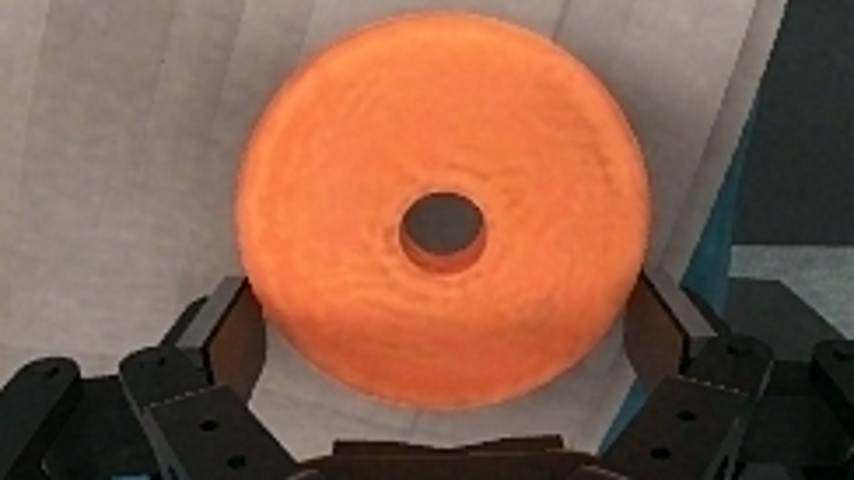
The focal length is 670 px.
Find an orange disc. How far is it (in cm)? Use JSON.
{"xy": [439, 113], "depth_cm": 12.7}
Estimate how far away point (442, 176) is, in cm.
13.0
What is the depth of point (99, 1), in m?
0.14
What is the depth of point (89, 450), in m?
0.09
